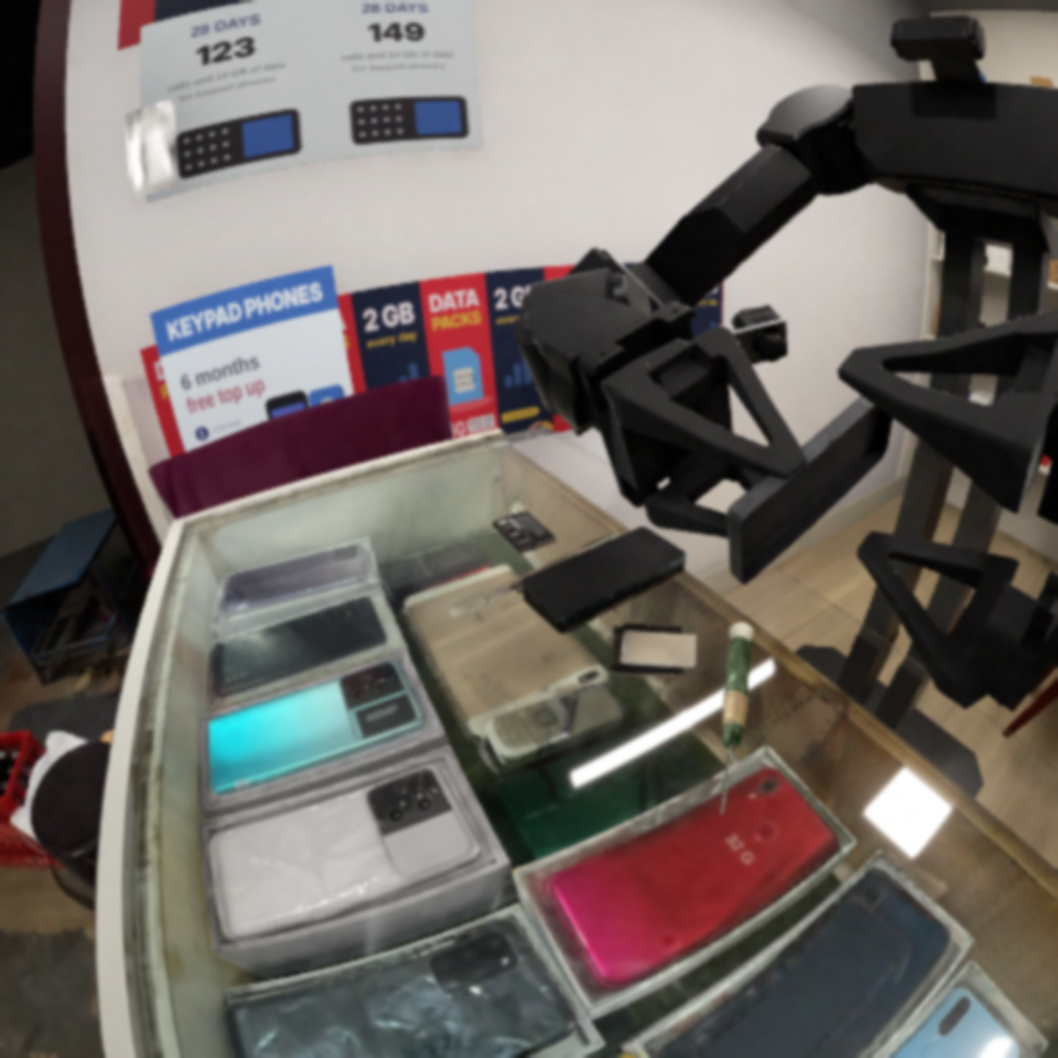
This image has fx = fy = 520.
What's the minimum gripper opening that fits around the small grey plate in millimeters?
51 mm.
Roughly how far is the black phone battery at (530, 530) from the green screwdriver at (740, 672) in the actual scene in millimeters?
214 mm.
